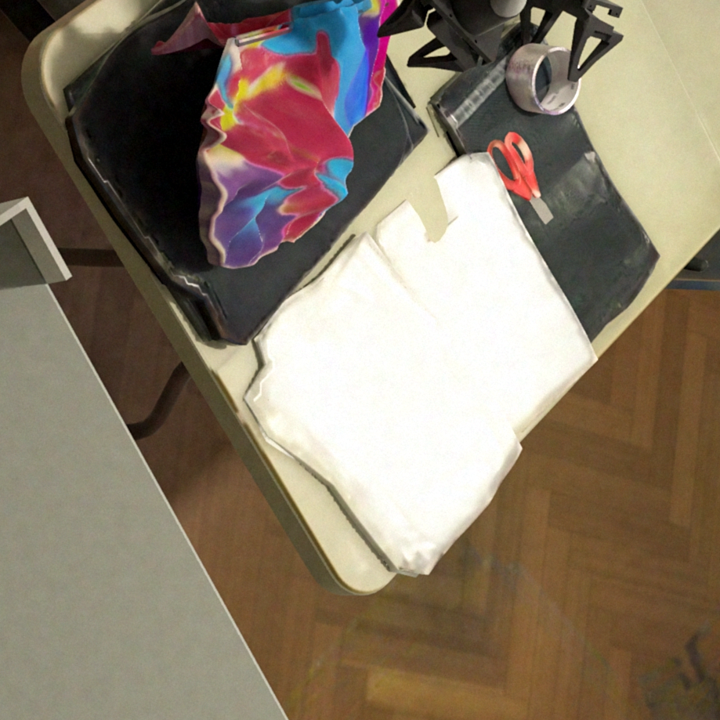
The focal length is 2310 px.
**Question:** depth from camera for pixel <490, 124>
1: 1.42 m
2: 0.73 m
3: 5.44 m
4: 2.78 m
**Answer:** 4

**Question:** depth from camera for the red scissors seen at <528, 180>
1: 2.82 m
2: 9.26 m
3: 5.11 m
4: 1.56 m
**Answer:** 1

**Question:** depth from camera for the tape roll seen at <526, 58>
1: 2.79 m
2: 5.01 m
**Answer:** 1

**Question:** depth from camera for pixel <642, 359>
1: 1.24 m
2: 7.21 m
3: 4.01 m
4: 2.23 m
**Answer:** 3

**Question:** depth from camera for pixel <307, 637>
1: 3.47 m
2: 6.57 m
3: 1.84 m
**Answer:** 1

